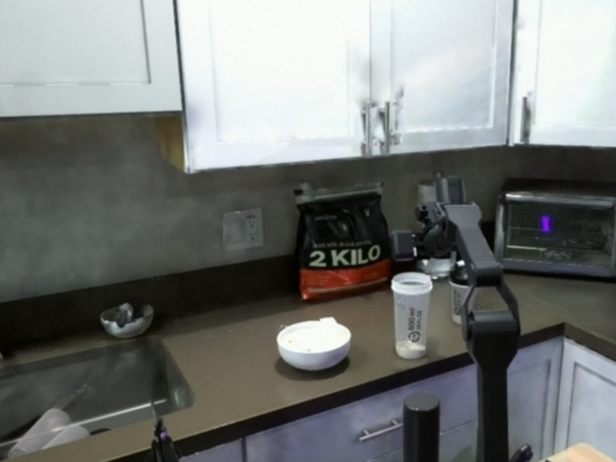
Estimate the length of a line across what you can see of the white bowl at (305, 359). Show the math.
Real size ≈ 15.7 cm
Edge pixels: (278, 345), (349, 345)
Size in the image = 349 - 278 = 71 px
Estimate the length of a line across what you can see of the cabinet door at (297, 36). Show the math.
Real size ≈ 45.0 cm
Edge pixels: (179, 38), (369, 36)
Size in the image = √((369 - 179)² + (38 - 36)²) = 190 px
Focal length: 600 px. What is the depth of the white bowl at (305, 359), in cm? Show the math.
Depth = focal length · real size / size in the image = 600 · 15.7 / 71 = 132.7 cm
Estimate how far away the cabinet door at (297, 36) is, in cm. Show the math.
Depth = focal length · real size / size in the image = 600 · 45.0 / 190 = 142.1 cm
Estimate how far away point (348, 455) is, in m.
1.33
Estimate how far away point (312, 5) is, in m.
1.38
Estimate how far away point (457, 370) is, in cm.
145.0
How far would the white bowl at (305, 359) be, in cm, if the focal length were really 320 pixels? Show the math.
Depth = focal length · real size / size in the image = 320 · 15.7 / 71 = 70.8 cm
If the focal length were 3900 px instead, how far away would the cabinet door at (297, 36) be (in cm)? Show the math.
Depth = focal length · real size / size in the image = 3900 · 45.0 / 190 = 923.7 cm
